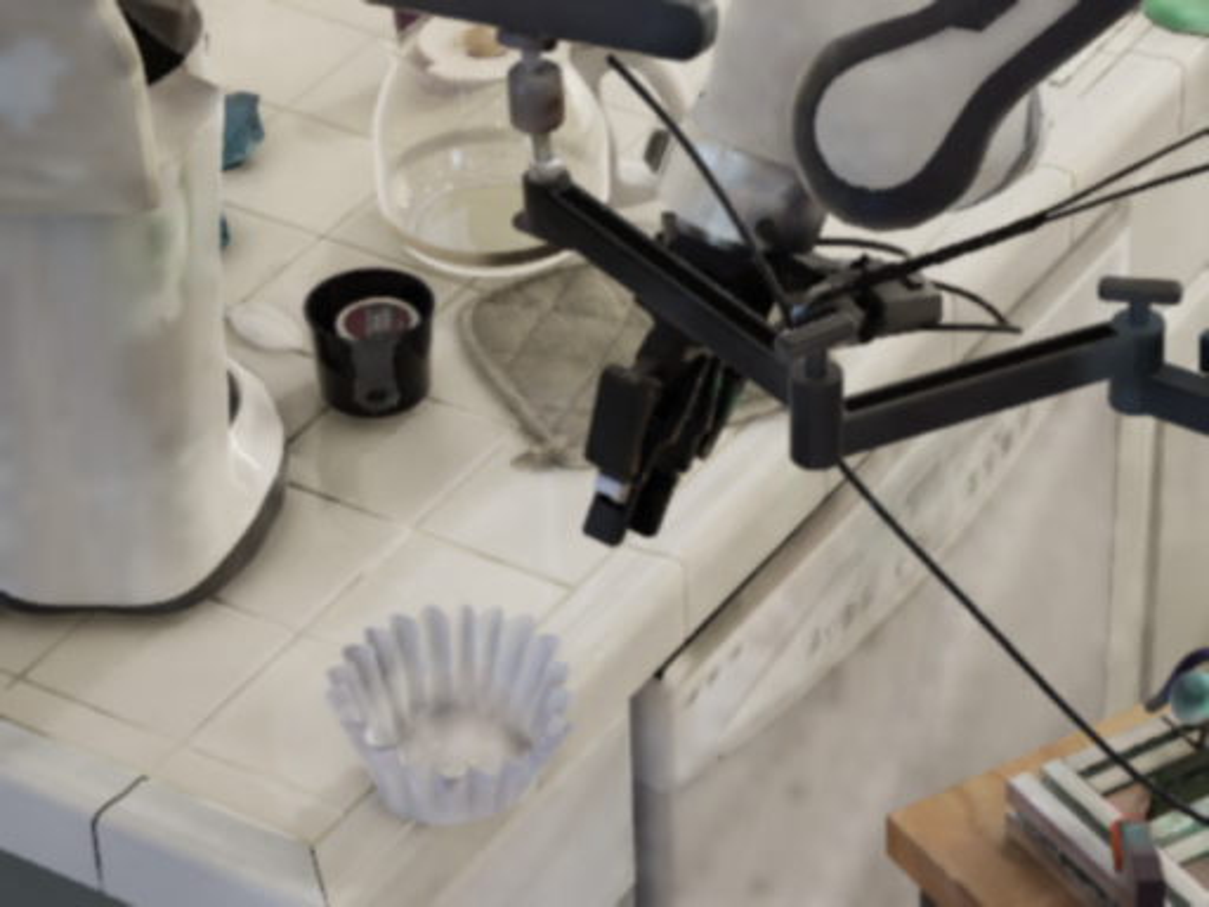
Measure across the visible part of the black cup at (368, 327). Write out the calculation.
Actual span ≈ 9.4 cm
Opposite edges: (368, 267), (368, 418)
Span in the image = 418 - 267 = 151 px
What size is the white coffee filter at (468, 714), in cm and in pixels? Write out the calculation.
Actual span ≈ 11.5 cm
Opposite edges: (414, 619), (518, 802)
Span in the image = √((518 - 414)² + (802 - 619)²) = 210 px
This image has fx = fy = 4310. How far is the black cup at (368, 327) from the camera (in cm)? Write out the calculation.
Depth = focal length · actual span / span in the image = 4310 · 9.4 / 151 = 268.3 cm
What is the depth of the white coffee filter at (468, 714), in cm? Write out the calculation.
Depth = focal length · actual span / span in the image = 4310 · 11.5 / 210 = 236.0 cm
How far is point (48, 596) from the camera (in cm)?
240.5
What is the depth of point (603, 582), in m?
2.428
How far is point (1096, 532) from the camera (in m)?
2.968
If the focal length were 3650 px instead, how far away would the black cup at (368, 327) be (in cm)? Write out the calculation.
Depth = focal length · actual span / span in the image = 3650 · 9.4 / 151 = 227.2 cm
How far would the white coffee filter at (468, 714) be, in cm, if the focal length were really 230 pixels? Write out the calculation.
Depth = focal length · actual span / span in the image = 230 · 11.5 / 210 = 12.6 cm
